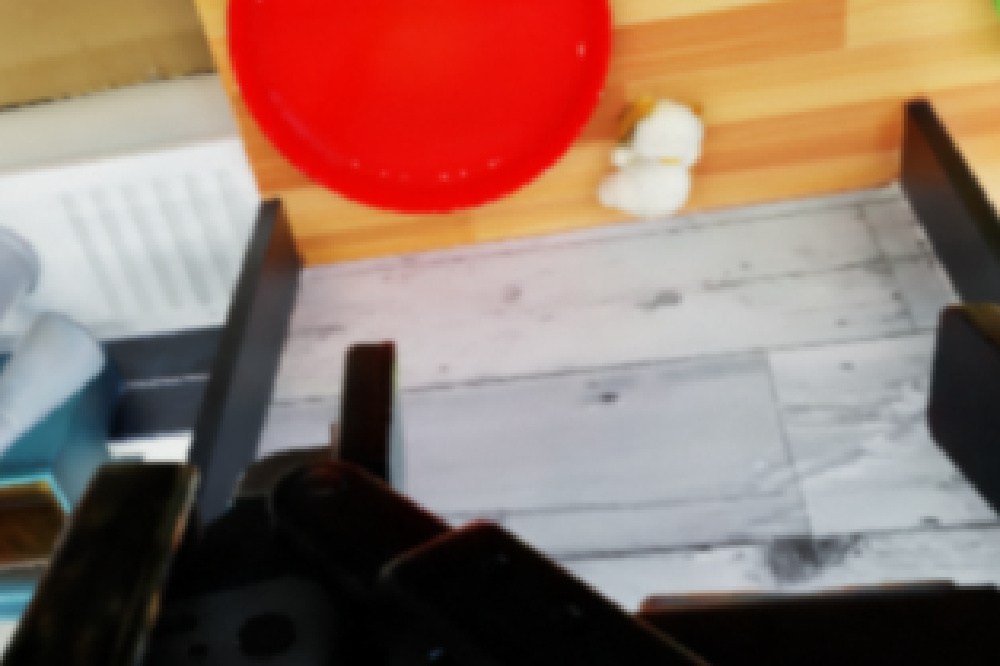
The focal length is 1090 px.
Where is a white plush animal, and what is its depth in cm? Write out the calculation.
Pixel: (644, 192)
Edges: (633, 216), (669, 102)
Size in pixels = √((669 − 633)² + (216 − 102)²) = 120 px
True size ≈ 5.9 cm
Distance = focal length × true size / size in pixels = 1090 × 5.9 / 120 = 53.6 cm
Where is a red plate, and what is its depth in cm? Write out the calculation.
Pixel: (421, 71)
Edges: (226, 28), (611, 28)
Size in pixels = 611 − 226 = 385 px
True size ≈ 18.4 cm
Distance = focal length × true size / size in pixels = 1090 × 18.4 / 385 = 52.1 cm
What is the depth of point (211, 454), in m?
0.45
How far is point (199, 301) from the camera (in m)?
0.65
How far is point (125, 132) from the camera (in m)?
0.62
